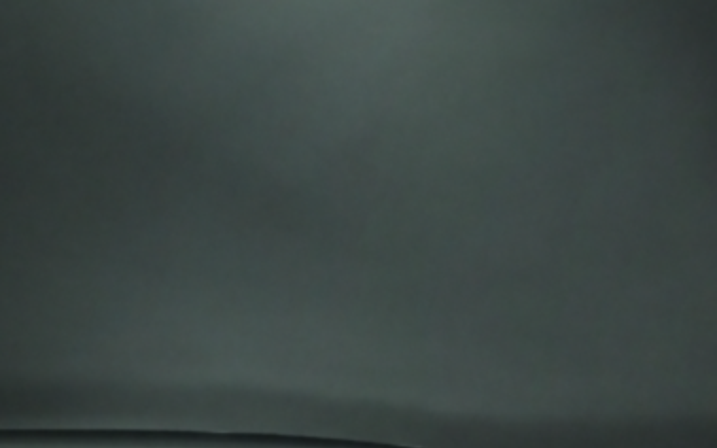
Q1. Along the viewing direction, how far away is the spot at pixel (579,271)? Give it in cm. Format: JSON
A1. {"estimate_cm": 24.5}

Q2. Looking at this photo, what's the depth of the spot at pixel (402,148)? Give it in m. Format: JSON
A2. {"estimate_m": 0.247}

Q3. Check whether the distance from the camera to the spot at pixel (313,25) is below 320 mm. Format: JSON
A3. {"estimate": true}

